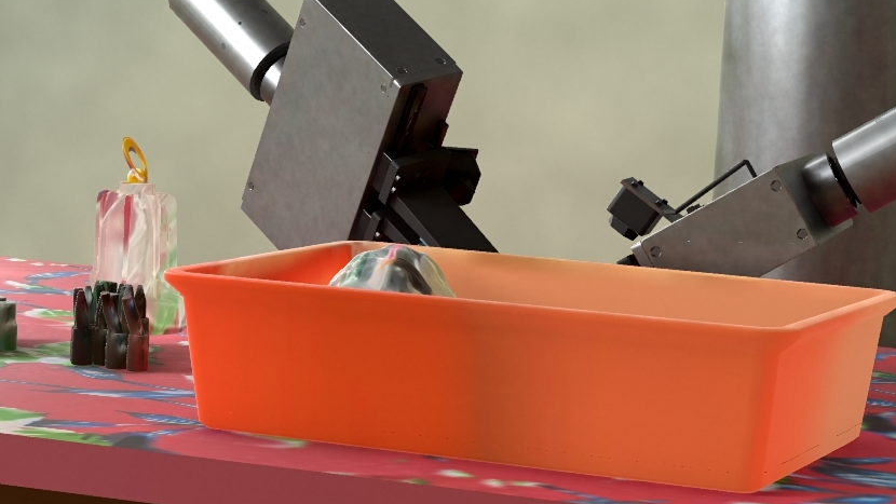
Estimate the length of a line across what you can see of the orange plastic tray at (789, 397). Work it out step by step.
Physical size ~ 30.5 cm
Opposite edges: (187, 331), (866, 396)
Size in the image = sqrt((866 - 187)**2 + (396 - 331)**2) = 682 px
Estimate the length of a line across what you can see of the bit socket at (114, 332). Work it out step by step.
Physical size ~ 3.2 cm
Opposite edges: (113, 304), (117, 368)
Size in the image = sqrt((117 - 113)**2 + (368 - 304)**2) = 64 px
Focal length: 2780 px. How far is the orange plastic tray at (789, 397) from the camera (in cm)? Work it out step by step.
Distance from the camera = focal length * physical size / size in the image = 2780 * 30.5 / 682 = 124.3 cm
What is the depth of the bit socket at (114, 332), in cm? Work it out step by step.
Distance from the camera = focal length * physical size / size in the image = 2780 * 3.2 / 64 = 139.0 cm
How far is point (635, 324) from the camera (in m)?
1.13
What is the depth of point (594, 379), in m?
1.15
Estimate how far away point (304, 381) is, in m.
1.20
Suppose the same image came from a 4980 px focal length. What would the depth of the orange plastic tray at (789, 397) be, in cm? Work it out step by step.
Distance from the camera = focal length * physical size / size in the image = 4980 * 30.5 / 682 = 222.7 cm
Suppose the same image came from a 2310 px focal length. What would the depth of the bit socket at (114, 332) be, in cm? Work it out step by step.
Distance from the camera = focal length * physical size / size in the image = 2310 * 3.2 / 64 = 115.5 cm
